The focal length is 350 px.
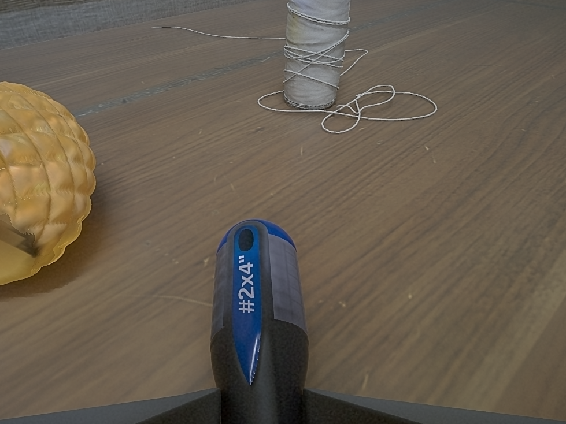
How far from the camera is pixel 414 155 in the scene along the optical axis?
27.6 centimetres

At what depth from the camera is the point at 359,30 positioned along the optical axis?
1.743ft

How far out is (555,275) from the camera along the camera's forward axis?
19.4cm

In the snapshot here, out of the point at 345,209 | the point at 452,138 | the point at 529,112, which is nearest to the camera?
the point at 345,209

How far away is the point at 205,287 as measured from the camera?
175 mm

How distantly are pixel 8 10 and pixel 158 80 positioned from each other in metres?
0.264

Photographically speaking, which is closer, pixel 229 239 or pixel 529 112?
pixel 229 239

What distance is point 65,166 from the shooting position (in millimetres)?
151

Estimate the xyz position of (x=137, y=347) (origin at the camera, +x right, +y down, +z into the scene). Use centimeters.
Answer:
(-6.4, 5.9, 14.9)

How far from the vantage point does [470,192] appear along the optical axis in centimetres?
24.3

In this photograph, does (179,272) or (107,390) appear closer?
(107,390)

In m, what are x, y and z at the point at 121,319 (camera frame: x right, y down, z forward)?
(-0.076, 0.050, 0.158)

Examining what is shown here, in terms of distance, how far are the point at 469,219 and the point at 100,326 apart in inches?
8.38

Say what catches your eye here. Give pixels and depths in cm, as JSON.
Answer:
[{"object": "white string spool", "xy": [308, 15], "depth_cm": 27.4}, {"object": "loose white string", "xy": [381, 119], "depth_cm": 31.5}]

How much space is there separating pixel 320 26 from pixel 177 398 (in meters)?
0.282

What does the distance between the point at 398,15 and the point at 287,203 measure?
1.737 ft

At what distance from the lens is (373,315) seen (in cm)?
16.9

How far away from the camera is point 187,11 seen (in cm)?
60.6
